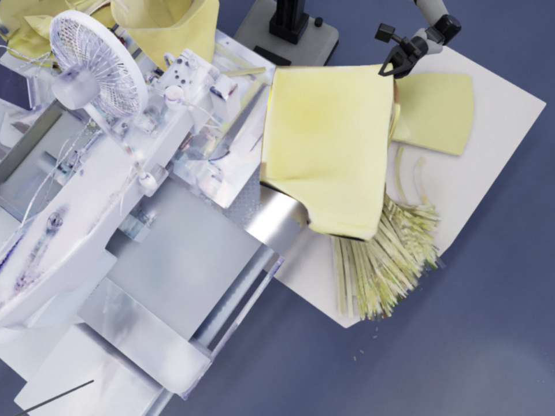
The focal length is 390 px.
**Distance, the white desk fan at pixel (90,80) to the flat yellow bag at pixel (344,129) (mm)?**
607 mm

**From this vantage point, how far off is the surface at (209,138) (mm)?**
1126 mm

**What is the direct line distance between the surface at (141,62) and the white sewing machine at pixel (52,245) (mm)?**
653 mm

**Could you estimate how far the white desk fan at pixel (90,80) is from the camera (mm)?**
635 mm

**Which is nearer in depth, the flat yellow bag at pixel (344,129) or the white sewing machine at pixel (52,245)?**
the white sewing machine

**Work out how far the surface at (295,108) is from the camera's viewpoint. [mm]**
1041 mm

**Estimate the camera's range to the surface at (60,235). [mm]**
781 mm

